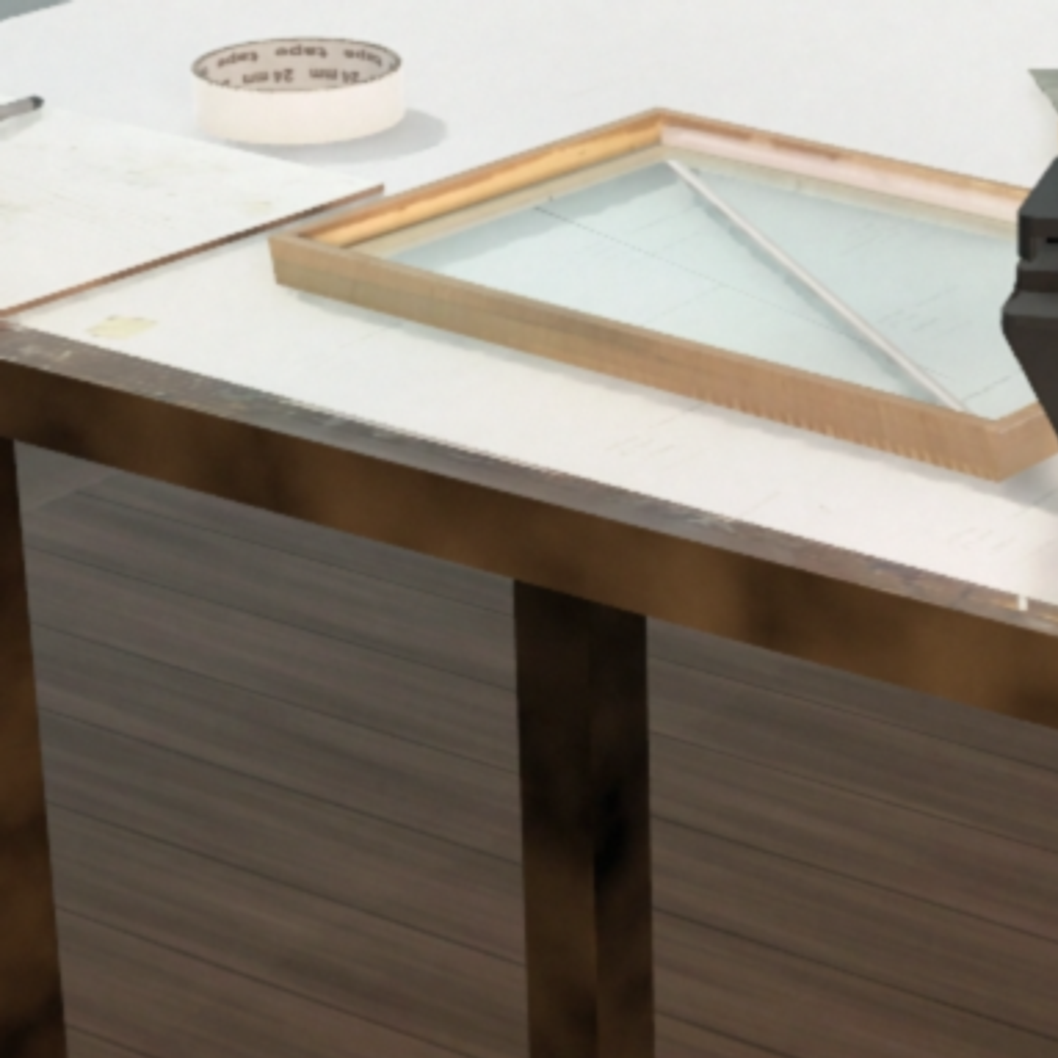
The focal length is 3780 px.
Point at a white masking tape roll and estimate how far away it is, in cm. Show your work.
Pixel: (332, 70)
Endpoints: (193, 89), (402, 89)
Size in the image = 402 - 193 = 209 px
Real size: about 8.3 cm
Distance from the camera = focal length * real size / size in the image = 3780 * 8.3 / 209 = 150.1 cm
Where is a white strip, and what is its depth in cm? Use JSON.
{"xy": [813, 285], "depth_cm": 130.9}
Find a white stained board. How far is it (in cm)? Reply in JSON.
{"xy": [70, 180], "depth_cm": 144.2}
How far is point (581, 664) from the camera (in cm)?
187.7
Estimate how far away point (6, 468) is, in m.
1.548
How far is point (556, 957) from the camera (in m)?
1.954
